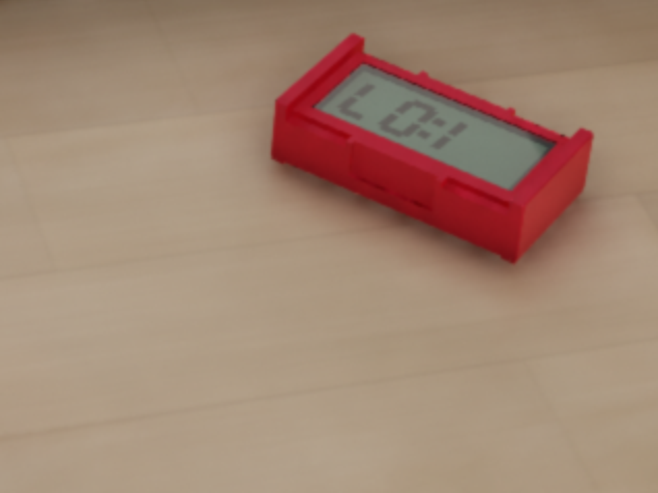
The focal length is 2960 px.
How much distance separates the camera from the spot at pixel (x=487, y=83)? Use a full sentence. The camera sees the spot at pixel (x=487, y=83) at a depth of 68.9 cm.
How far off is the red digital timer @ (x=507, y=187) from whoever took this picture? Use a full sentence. The red digital timer @ (x=507, y=187) has a depth from the camera of 63.5 cm.
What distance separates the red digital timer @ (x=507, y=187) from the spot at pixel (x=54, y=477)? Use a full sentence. The estimated distance from the spot at pixel (x=54, y=477) to the red digital timer @ (x=507, y=187) is 12.4 cm.
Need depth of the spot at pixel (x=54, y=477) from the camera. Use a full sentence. From the lens, the spot at pixel (x=54, y=477) is about 57.3 cm away.
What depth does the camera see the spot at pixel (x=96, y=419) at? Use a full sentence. The camera sees the spot at pixel (x=96, y=419) at a depth of 58.7 cm.
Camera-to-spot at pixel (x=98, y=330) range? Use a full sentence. From where the picture was taken, the spot at pixel (x=98, y=330) is about 60.8 cm away.
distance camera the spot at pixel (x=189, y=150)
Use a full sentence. From the viewpoint of this photo, the spot at pixel (x=189, y=150) is 65.9 cm away.
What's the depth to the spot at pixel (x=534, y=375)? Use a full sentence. From the lens, the spot at pixel (x=534, y=375) is about 60.8 cm away.
